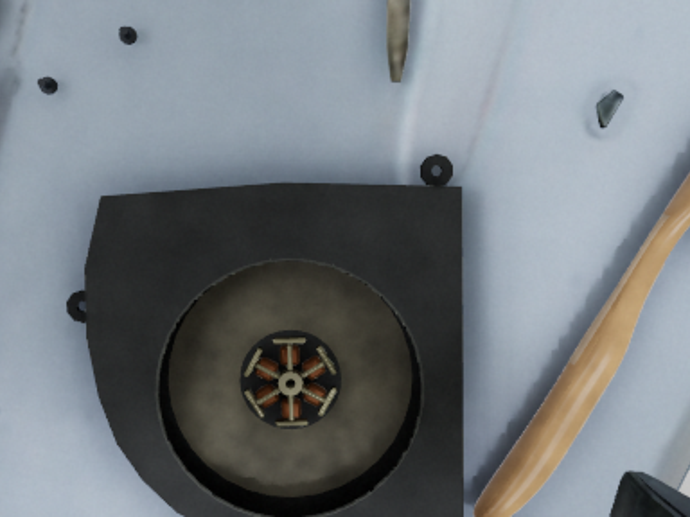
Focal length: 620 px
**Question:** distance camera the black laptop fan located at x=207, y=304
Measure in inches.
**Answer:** Around 5.8 in.

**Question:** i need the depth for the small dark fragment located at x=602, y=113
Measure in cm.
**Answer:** Maybe 15.1 cm.

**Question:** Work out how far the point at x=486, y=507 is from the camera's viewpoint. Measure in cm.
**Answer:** About 15.1 cm.

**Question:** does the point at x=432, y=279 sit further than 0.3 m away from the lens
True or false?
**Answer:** false

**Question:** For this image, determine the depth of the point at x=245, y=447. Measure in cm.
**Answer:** Roughly 15.2 cm.

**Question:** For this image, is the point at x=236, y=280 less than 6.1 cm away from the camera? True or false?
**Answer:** false

